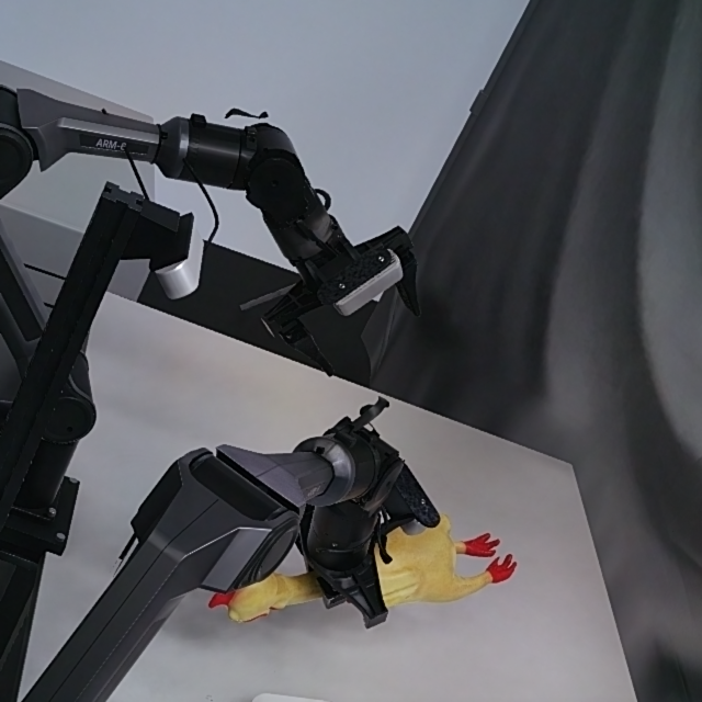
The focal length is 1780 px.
Please tell me the depth of point (488, 477) as seen from the camera.
229 centimeters

Which object, point (7, 113) or point (135, 483), has more distance to the camera?
point (135, 483)

Farther one, point (328, 432) or point (83, 179)?
point (83, 179)

Depth-wise, point (559, 607) or point (443, 536): which comes first?
point (443, 536)

What is the direct line distance between point (443, 536) and point (83, 179)?
91 centimeters

